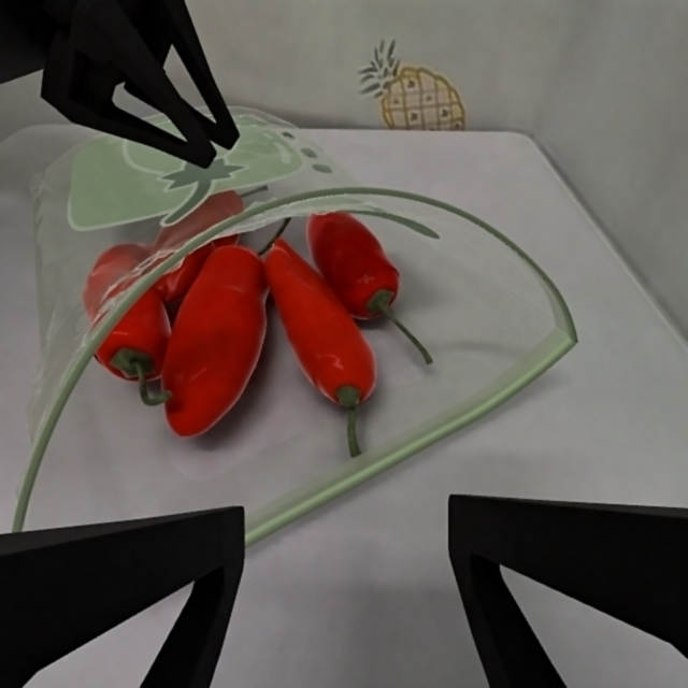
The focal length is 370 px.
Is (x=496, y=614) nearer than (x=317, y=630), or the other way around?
(x=496, y=614)

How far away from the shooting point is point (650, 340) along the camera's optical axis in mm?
231

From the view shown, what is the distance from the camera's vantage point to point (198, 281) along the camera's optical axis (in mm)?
202

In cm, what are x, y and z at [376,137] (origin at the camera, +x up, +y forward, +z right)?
(24.1, 42.8, 3.8)

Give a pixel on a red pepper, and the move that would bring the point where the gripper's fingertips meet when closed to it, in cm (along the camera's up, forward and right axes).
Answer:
[198, 385], offset (2.6, 7.2, -6.3)

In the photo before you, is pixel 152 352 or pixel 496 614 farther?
pixel 152 352

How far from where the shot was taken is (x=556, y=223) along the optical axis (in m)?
0.32

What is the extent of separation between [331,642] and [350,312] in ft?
0.51

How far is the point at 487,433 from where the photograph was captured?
0.19m

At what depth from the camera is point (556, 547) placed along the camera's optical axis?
0.147ft

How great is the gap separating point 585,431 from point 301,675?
0.553ft

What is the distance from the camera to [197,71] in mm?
218

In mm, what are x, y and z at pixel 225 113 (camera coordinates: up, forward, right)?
(145, 231, -75)

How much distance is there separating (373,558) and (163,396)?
0.354ft

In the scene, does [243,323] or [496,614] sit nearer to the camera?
[496,614]

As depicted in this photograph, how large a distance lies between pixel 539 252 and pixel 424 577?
0.25 m

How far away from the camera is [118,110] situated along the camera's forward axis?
0.21m

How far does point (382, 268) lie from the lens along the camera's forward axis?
211mm
